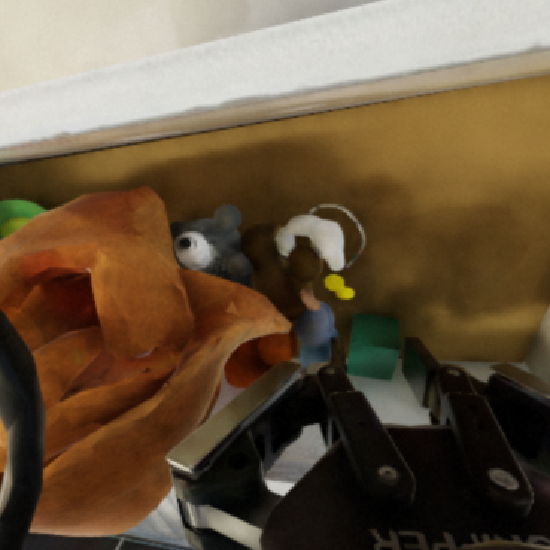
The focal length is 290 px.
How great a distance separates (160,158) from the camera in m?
0.178

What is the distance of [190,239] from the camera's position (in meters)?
0.149

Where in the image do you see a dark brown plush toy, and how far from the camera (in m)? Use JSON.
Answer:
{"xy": [272, 272], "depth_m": 0.148}

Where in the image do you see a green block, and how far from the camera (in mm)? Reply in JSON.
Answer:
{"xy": [379, 337], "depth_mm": 166}

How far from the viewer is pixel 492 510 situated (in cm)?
5.1

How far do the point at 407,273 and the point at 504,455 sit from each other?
0.115m

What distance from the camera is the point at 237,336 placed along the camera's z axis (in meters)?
0.134

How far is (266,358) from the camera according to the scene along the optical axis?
0.560 ft

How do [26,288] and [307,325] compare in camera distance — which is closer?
[26,288]

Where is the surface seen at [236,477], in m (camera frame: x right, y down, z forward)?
(-0.009, 0.052, 0.066)

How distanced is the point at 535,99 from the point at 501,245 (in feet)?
0.197

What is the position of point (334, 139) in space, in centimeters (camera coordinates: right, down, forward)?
(3.1, -5.9, 15.0)

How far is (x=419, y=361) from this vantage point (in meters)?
0.127

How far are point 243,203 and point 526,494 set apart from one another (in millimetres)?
167

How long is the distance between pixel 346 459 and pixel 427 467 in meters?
0.021

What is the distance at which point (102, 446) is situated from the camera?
91 mm

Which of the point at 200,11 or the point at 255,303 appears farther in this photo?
the point at 200,11

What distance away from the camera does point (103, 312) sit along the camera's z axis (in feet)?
0.376

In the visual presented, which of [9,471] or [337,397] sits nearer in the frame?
[9,471]
